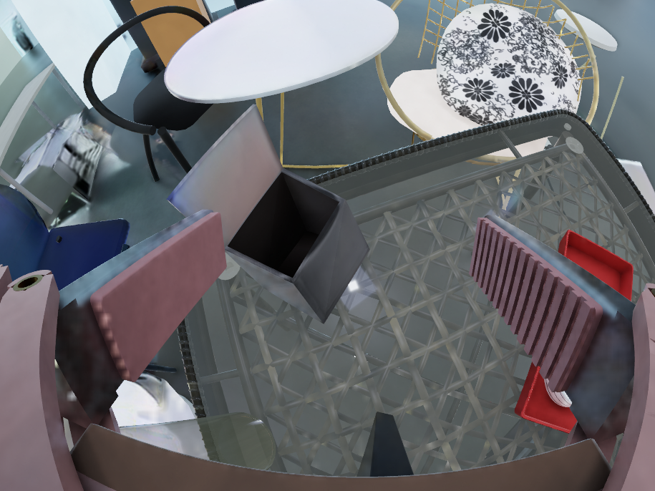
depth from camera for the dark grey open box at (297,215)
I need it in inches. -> roughly 11.2 in
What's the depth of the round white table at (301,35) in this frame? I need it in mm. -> roughly 500 mm
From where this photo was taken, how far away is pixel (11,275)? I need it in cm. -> roughly 53.8 cm
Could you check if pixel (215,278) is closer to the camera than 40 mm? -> no
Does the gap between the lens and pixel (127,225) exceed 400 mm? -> yes
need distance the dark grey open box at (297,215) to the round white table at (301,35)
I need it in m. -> roughly 0.431 m
